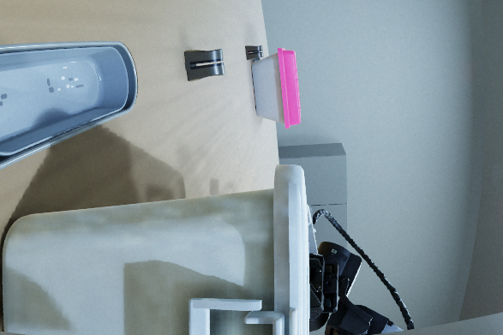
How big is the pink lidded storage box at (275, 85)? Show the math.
Physical size ≈ 20.9 cm
Endpoints: (272, 54), (279, 122)
Size in pixels = √((279 - 272)² + (122 - 54)²) = 68 px
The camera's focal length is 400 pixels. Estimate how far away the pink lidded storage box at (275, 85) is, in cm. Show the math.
Distance from the camera = focal length · physical size / size in pixels = 400 · 20.9 / 68 = 122.9 cm
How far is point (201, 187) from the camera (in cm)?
55.9
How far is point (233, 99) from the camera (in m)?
0.847
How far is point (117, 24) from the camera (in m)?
0.322
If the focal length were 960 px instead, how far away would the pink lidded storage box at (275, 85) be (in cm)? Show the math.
Distance from the camera = focal length · physical size / size in pixels = 960 · 20.9 / 68 = 295.1 cm
